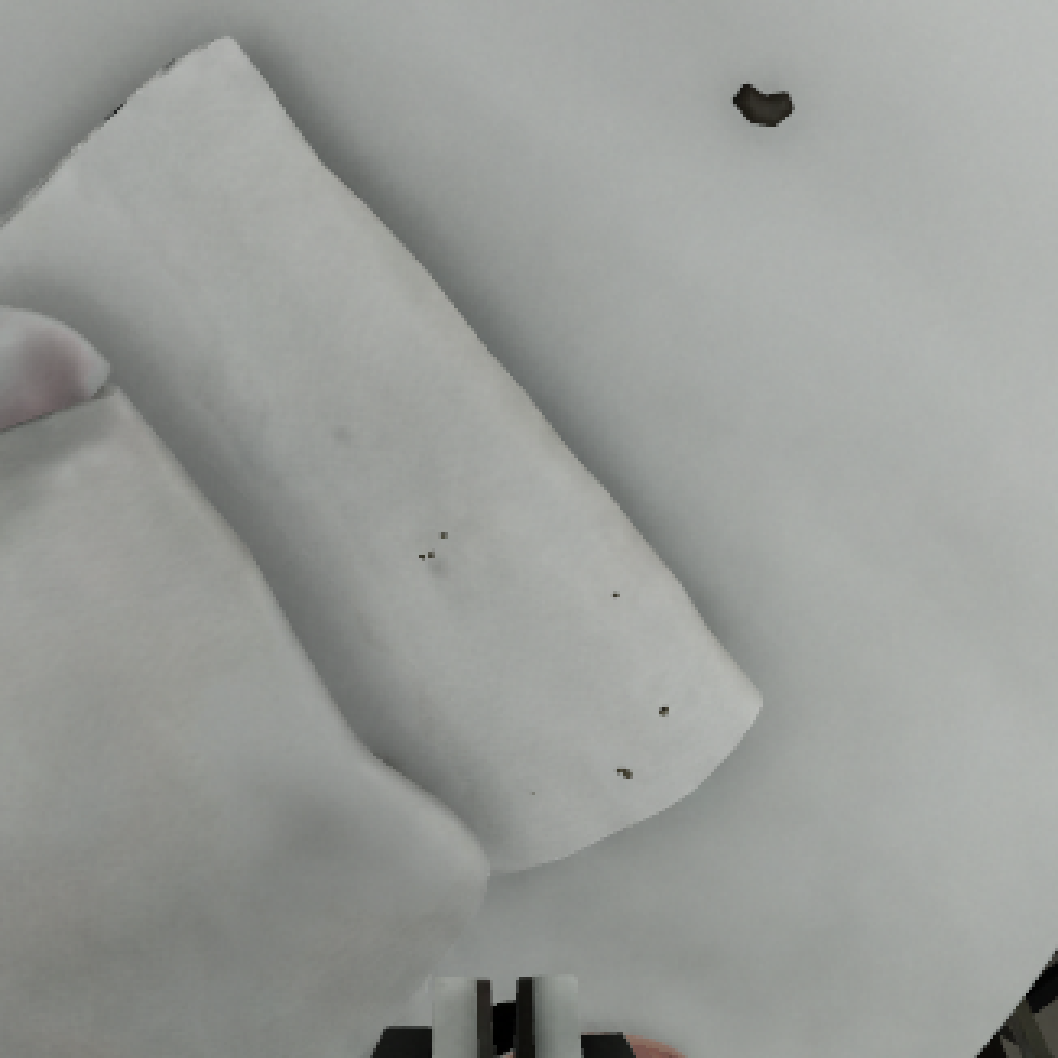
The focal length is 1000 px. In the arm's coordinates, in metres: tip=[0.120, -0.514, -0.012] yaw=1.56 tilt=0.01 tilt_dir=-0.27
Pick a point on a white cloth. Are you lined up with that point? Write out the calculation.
White cloth: at (66, 686)
Where the gripper would land: (499, 691)
Error right in the image ~ -0.062 m
Error up in the image ~ 0.018 m
Image right, in the arm's axes = (cos(yaw), sin(yaw)) = (cos(1.56), sin(1.56)) = (0.011, 1.000)
Image up, in the arm's axes = (-sin(yaw), cos(yaw)) = (-1.000, 0.011)
Move = error right * image right + error up * image up = -0.062 * (0.011, 1.000) + 0.018 * (-1.000, 0.011) = (-0.019, -0.062) m
New position = tip + move = (0.120, -0.514) + (-0.019, -0.062) = (0.101, -0.576) m
Length of the move = sqrt((-0.019)**2 + (-0.062)**2) = 0.065 m
Lined up (within 0.02 m)? 0.065 >= 0.02, so no
